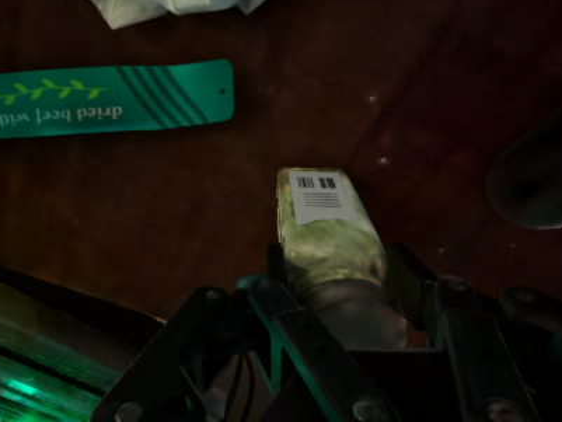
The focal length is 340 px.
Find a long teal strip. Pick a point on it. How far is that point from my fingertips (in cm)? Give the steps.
Where the fingertips would meet: at (331, 258), depth ~ 16.8 cm
Long teal strip: at (20, 96), depth ~ 18.9 cm
Forward = object depth - fingertip depth = 18.9 - 16.8 = 2.1 cm
Right of the fingertips ~ -16.5 cm
Down from the fingertips ~ -8.5 cm
Total distance = sqrt(forward**2 + right**2 + down**2) = sqrt(2.1**2 + (-16.5)**2 + (-8.5)**2) = 18.7 cm
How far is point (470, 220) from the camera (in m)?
0.232
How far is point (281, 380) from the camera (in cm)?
9.7
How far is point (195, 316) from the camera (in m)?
0.104
